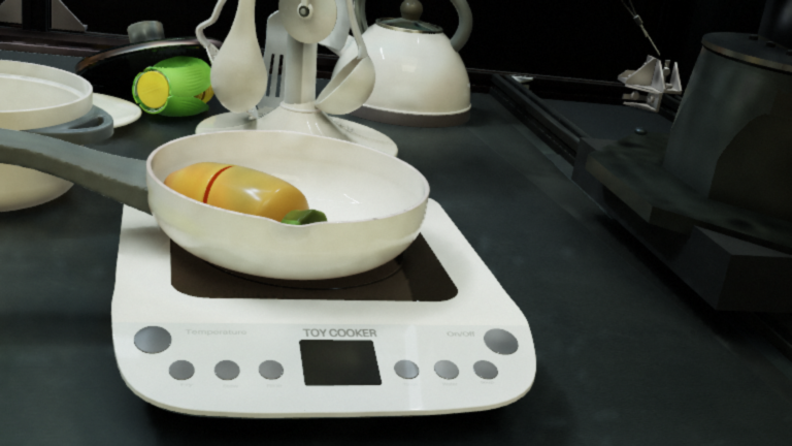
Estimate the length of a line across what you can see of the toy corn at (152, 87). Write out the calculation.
Physical size ~ 2.5 cm
Edges: (148, 72), (159, 107)
Size in pixels = sqrt((159 - 148)**2 + (107 - 72)**2) = 37 px
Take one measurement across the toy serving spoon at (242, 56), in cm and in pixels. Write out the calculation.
Physical size ~ 3.0 cm
Edges: (215, 56), (261, 56)
Size in pixels = 261 - 215 = 46 px
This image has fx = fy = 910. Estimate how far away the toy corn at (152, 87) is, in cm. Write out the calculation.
Distance = focal length * physical size / size in pixels = 910 * 2.5 / 37 = 61.5 cm
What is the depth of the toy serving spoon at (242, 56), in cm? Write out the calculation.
Distance = focal length * physical size / size in pixels = 910 * 3.0 / 46 = 59.3 cm
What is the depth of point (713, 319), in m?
0.462
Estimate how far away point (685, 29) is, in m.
0.921
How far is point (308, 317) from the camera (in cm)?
33.3
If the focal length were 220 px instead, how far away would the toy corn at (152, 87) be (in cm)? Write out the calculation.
Distance = focal length * physical size / size in pixels = 220 * 2.5 / 37 = 14.9 cm
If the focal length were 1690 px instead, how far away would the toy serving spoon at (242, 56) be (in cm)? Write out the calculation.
Distance = focal length * physical size / size in pixels = 1690 * 3.0 / 46 = 110.2 cm
